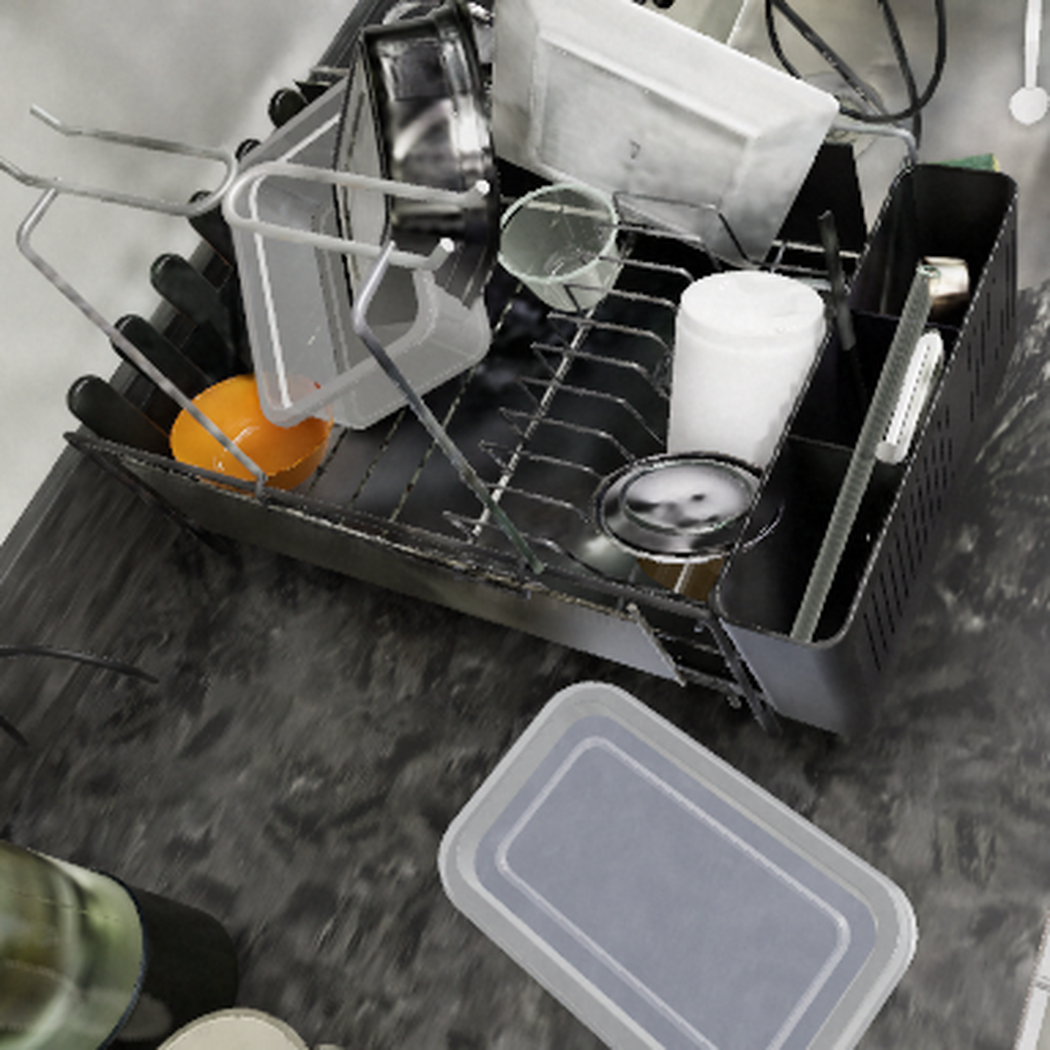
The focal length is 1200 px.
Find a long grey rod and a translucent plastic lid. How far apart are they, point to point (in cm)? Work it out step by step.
Long grey rod: pixel (879, 411), depth ≈ 50.3 cm
Translucent plastic lid: pixel (649, 955), depth ≈ 60.7 cm
Difference in the image plane ≈ 28.2 cm
Depth difference = 60.7 - 50.3 = 10.4 cm
Total distance = sqrt(difference in the image plane^2 + depth difference^2) = sqrt(28.2^2 + 10.4^2) = 30.1 cm
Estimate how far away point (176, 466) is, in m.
0.627
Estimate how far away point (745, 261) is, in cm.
73.7
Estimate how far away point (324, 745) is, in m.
0.715
